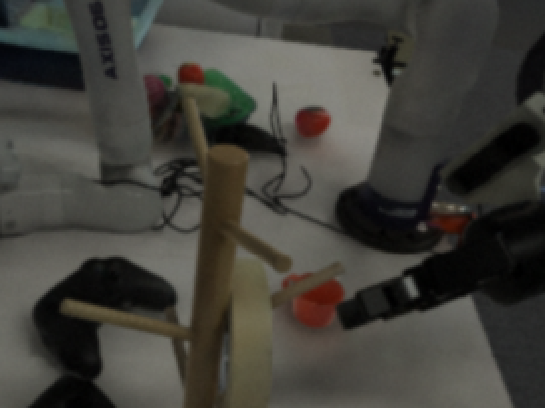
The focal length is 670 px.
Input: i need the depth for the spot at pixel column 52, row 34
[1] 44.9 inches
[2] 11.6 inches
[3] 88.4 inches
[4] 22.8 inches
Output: [1] 44.9 inches
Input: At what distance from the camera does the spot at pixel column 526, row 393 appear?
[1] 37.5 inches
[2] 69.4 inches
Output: [2] 69.4 inches
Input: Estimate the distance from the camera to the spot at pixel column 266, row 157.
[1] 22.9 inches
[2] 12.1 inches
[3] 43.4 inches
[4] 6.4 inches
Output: [3] 43.4 inches
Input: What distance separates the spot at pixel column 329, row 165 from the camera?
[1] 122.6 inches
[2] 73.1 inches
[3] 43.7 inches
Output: [3] 43.7 inches
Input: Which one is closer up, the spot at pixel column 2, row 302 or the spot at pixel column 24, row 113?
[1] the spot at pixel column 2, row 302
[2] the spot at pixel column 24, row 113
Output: [1] the spot at pixel column 2, row 302
